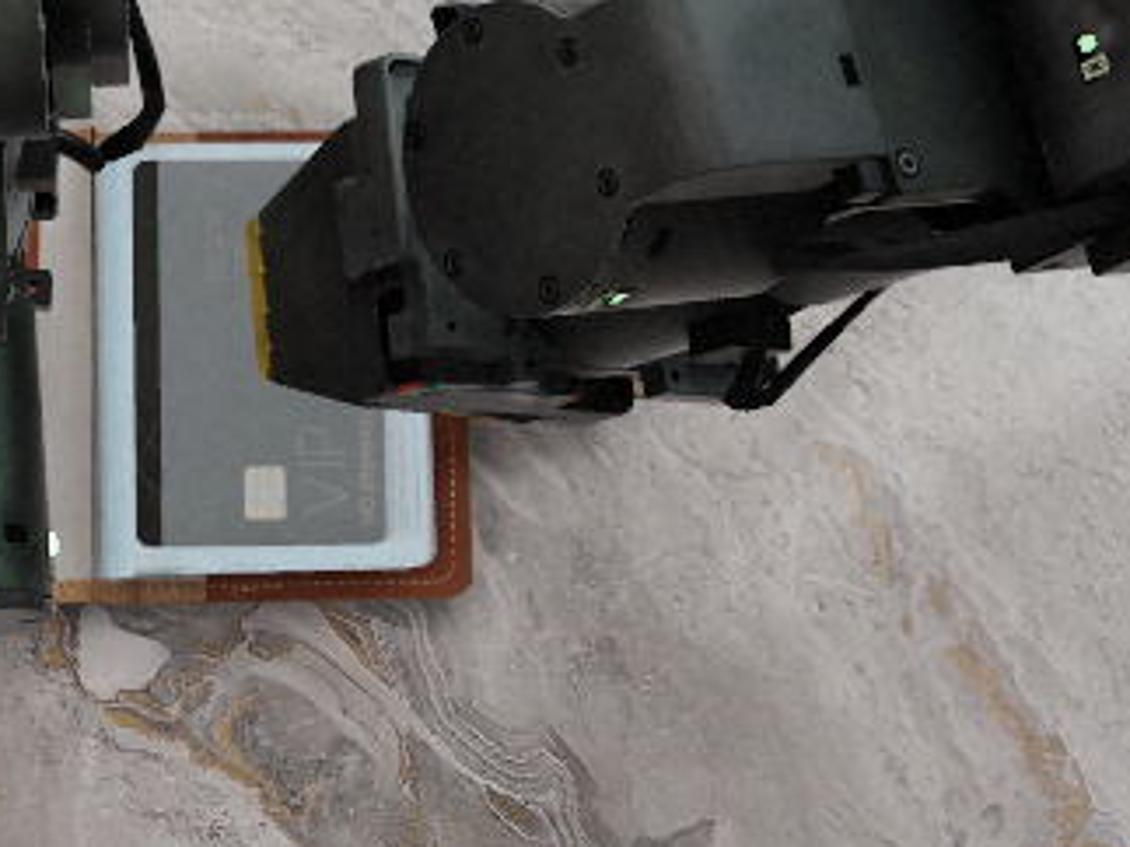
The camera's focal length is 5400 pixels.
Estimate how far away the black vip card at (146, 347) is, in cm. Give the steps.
Actual span ≈ 8.5 cm
Endpoints: (146, 161), (146, 546)
Span in pixels = 546 - 161 = 385 px
Depth = focal length × actual span / span in pixels = 5400 × 8.5 / 385 = 119.2 cm
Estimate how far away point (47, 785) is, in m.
1.17
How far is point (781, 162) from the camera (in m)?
0.94
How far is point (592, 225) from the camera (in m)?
0.95
